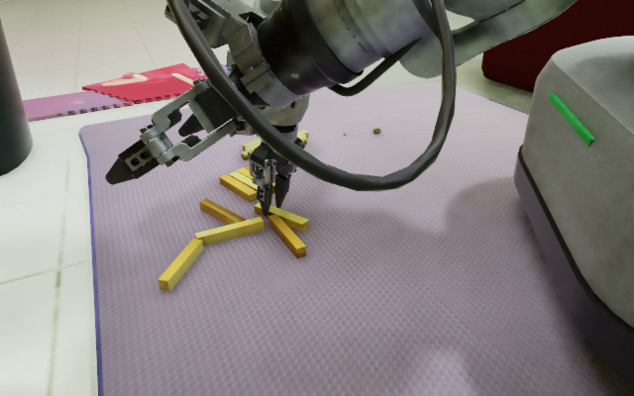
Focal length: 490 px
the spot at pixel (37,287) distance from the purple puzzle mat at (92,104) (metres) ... 0.808
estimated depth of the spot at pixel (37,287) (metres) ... 0.655
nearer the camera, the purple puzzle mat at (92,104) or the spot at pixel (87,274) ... spot at pixel (87,274)
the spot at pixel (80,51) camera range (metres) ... 1.983
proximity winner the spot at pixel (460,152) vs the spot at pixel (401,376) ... spot at pixel (401,376)
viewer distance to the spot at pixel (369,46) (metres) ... 0.288
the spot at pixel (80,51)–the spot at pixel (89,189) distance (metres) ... 1.351
